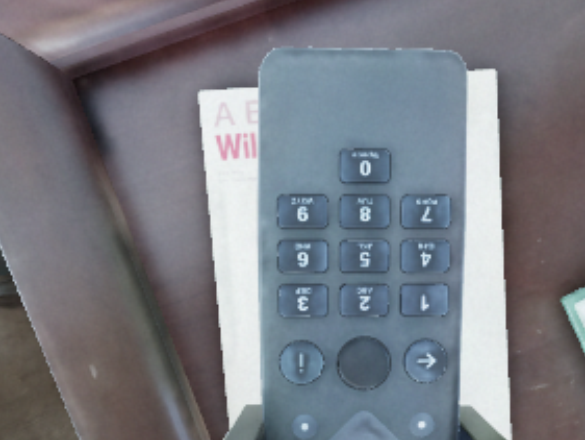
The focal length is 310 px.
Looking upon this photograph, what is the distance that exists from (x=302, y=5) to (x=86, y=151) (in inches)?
4.33

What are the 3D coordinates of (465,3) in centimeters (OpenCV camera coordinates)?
(7.8, -8.9, 14.9)

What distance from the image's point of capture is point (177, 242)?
146 mm

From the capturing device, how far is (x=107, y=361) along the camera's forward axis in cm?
11.8

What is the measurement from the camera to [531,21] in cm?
14.4

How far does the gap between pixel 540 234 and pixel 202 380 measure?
0.17 meters

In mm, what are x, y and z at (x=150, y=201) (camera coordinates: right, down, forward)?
(-60, -3, 150)

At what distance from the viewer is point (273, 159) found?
6.9 cm

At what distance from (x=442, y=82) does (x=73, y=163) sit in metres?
0.14

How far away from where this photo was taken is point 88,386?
0.370ft

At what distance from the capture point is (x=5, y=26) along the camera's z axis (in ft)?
0.48

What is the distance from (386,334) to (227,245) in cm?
8.8

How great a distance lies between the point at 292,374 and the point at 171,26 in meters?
0.15

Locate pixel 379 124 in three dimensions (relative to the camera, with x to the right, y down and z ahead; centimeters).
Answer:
(1.9, -1.8, 6.8)

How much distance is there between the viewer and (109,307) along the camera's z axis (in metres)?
0.12

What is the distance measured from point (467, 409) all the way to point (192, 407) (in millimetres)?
115

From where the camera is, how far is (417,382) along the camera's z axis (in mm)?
59

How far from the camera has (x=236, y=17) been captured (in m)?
0.16
